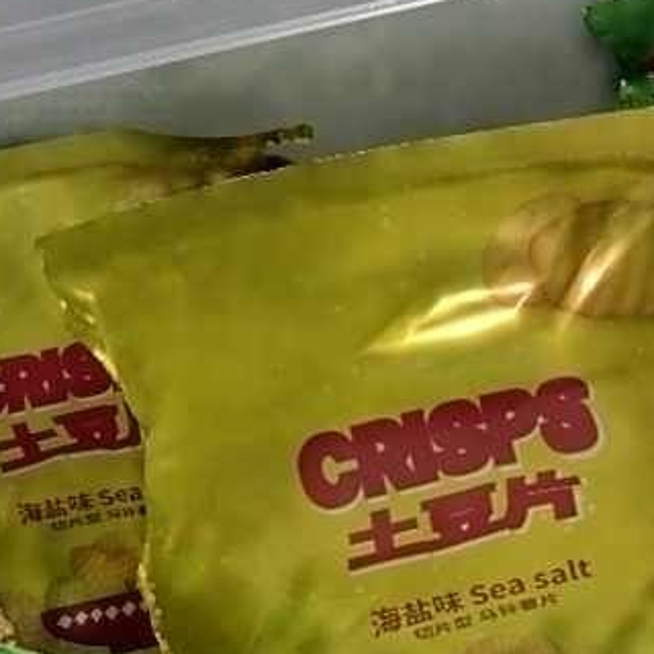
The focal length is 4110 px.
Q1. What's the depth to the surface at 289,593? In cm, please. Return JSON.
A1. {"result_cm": 104.0}

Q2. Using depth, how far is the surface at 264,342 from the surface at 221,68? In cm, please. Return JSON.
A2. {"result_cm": 12.0}

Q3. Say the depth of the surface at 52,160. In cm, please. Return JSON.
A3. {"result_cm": 114.5}

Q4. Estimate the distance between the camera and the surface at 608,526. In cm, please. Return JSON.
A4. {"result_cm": 103.8}

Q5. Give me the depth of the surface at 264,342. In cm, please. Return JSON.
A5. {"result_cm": 103.4}

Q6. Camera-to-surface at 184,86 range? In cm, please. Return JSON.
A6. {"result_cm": 113.2}

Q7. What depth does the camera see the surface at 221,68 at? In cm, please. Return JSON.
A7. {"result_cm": 112.7}

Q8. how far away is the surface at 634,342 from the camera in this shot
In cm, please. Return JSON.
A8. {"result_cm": 103.0}

